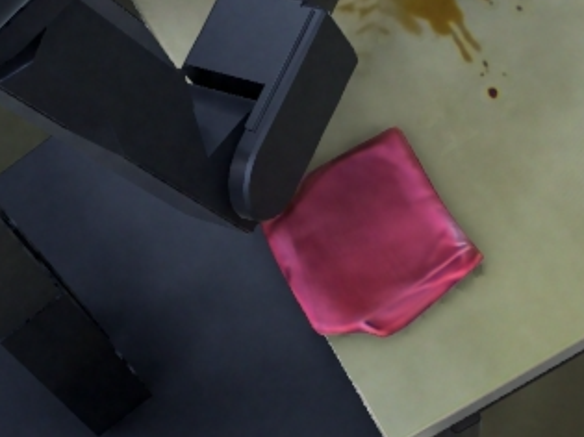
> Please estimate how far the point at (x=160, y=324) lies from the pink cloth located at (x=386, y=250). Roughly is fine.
62cm
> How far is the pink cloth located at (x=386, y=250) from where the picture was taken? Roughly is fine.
143cm
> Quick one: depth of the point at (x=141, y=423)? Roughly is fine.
195cm
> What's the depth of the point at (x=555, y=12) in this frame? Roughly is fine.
150cm
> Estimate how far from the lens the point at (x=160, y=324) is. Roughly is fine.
199cm
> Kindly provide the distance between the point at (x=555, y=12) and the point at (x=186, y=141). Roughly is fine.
48cm
